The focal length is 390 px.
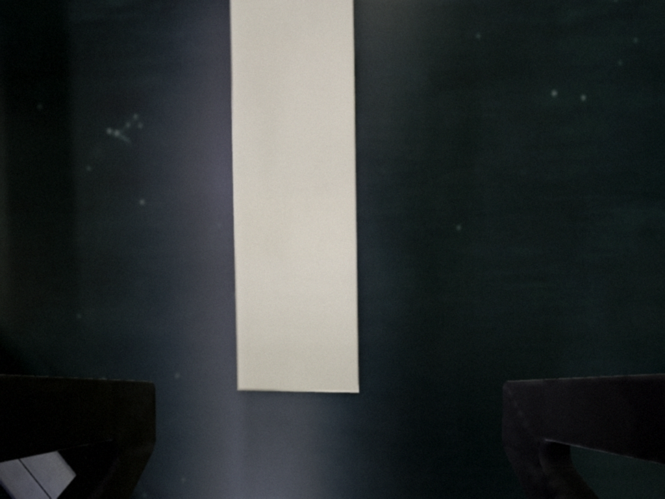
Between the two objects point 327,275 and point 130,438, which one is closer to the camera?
point 130,438

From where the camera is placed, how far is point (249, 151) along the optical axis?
16.2cm

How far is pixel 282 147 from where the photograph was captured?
162 mm

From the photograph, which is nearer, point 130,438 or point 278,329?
point 130,438

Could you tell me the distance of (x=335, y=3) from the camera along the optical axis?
0.16 metres

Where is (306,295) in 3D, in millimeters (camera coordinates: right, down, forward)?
(-11, 20, 163)

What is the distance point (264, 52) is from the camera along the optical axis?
0.529ft

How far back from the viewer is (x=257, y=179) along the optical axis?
16.2 cm

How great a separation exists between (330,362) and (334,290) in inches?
1.20

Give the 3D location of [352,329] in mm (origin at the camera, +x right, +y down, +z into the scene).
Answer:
(8, 33, 164)

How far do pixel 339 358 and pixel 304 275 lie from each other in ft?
0.13

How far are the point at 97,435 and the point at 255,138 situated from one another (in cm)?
12.5

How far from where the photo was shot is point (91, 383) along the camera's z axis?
0.203 ft

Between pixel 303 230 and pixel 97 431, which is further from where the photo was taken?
pixel 303 230

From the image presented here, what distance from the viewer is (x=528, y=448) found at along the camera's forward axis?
7.3 cm

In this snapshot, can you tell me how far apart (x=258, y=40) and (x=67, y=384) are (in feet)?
0.49

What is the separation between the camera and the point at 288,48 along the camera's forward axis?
161 millimetres
